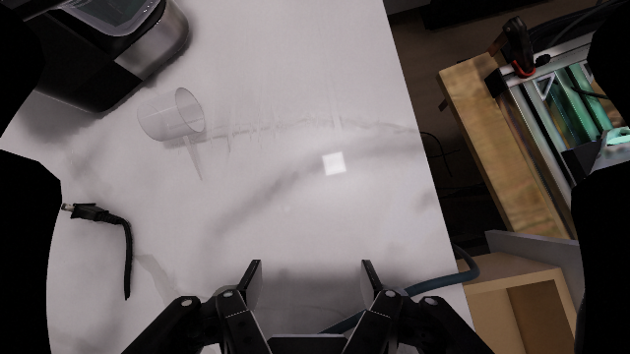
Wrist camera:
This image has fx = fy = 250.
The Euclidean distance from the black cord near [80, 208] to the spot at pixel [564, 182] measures 65 centimeters.
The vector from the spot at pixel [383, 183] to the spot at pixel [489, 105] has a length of 34 centimeters.
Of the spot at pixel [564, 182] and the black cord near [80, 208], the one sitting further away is the spot at pixel [564, 182].
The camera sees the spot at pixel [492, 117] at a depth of 45 centimeters.
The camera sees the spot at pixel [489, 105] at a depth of 45 centimeters.
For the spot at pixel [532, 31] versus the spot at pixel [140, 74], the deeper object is the spot at pixel [532, 31].
